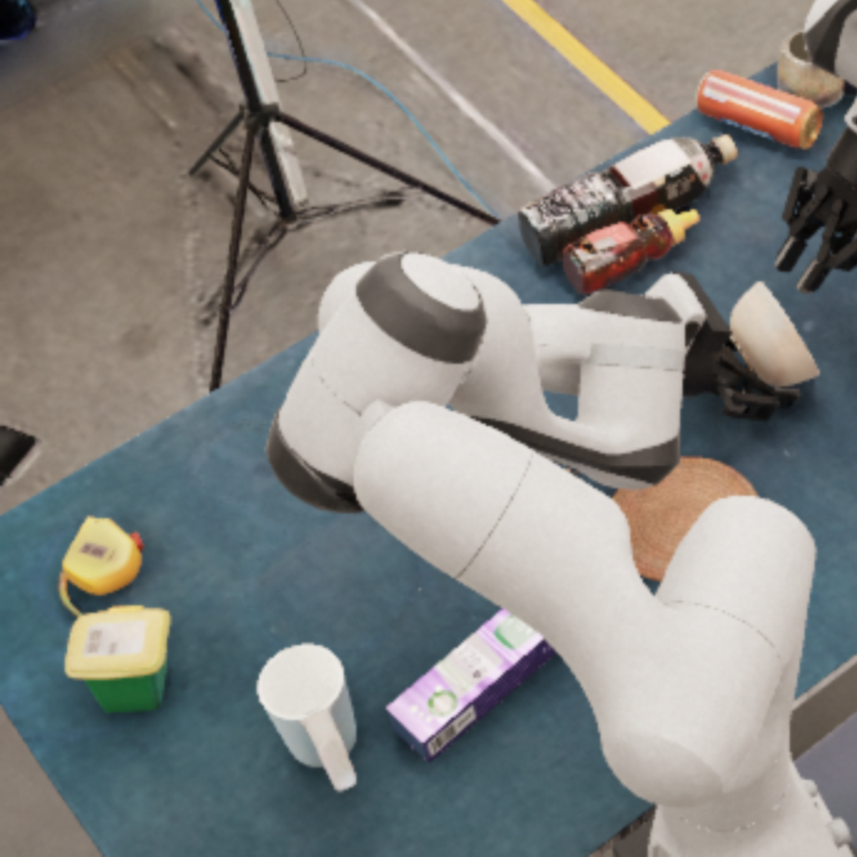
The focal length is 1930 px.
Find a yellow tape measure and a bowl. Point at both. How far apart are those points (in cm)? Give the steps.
Yellow tape measure: pixel (88, 559), depth ≈ 193.5 cm
Bowl: pixel (756, 312), depth ≈ 196.5 cm
Gap across the image ≈ 71.7 cm
Depth gap = 196.5 - 193.5 = 3.0 cm
Straight-line distance = sqrt(gap across the image^2 + depth gap^2) = sqrt(71.7^2 + 3.0^2) = 71.8 cm
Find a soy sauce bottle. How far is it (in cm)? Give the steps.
Pixel: (648, 173)
Edges: (523, 240), (720, 152)
Span in the image = sqrt((720 - 523)^2 + (240 - 152)^2) = 216 px
Physical span ≈ 25.3 cm
Depth = focal length * physical span / span in the image = 1930 * 25.3 / 216 = 226.1 cm
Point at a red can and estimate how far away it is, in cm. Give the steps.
Pixel: (803, 128)
Edges: (697, 87), (819, 130)
Span in the image = sqrt((819 - 697)^2 + (130 - 87)^2) = 129 px
Physical span ≈ 15.4 cm
Depth = focal length * physical span / span in the image = 1930 * 15.4 / 129 = 230.4 cm
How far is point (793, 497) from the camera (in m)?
1.96
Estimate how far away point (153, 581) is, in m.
1.95
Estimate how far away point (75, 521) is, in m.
2.01
